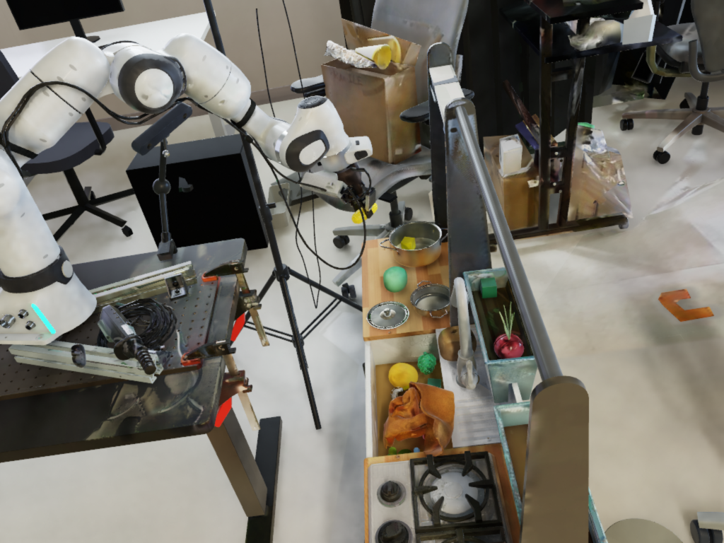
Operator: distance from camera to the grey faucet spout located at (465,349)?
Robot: Estimated at 1.18 metres.
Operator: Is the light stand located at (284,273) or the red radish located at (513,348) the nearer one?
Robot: Should be the red radish.
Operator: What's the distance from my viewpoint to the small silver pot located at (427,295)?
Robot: Roughly 1.48 metres.
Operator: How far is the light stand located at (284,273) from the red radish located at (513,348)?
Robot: The distance is about 1.03 metres.
